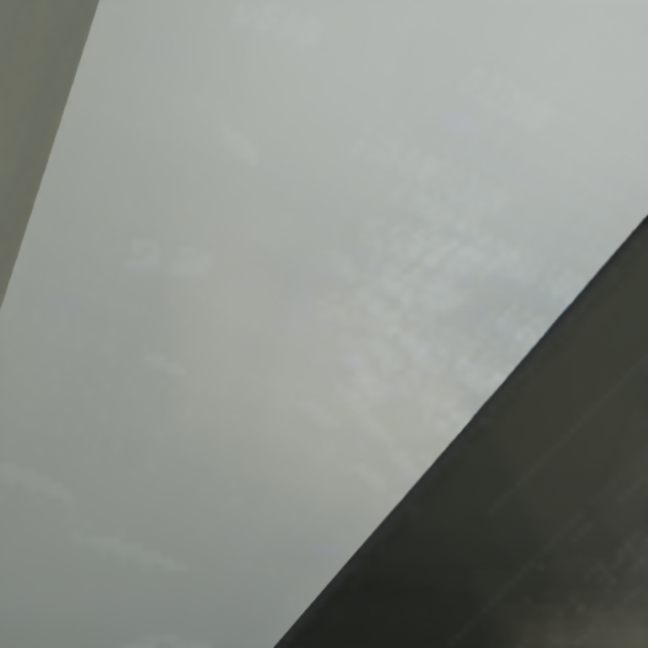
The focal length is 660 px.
From the camera's point of view, is the spot at column 276, row 211 more than 20 cm away?
A) No B) Yes
=> B) Yes
Figure out whether the spot at column 455, row 43 or the spot at column 467, row 504 is nearer the camera.
A) the spot at column 467, row 504 B) the spot at column 455, row 43
=> B) the spot at column 455, row 43
Which one's nearer, the spot at column 124, row 120 or the spot at column 384, row 266?
A) the spot at column 384, row 266 B) the spot at column 124, row 120
=> B) the spot at column 124, row 120
